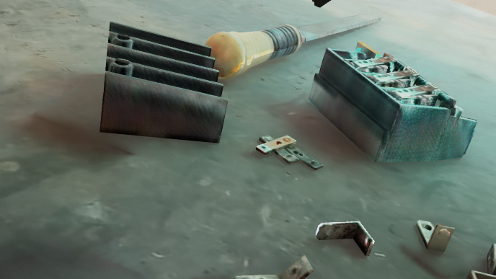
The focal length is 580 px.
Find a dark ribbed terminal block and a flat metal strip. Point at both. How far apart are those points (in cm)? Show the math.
Dark ribbed terminal block: pixel (165, 82), depth: about 34.4 cm
Flat metal strip: pixel (312, 161), depth: about 34.2 cm
Gap across the image: about 9.8 cm
Depth gap = 34.4 - 34.2 = 0.2 cm
Straight-line distance = sqrt(gap across the image^2 + depth gap^2) = sqrt(9.8^2 + 0.2^2) = 9.8 cm
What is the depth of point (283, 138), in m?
0.358
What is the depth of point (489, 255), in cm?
28.7
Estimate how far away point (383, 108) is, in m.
0.356
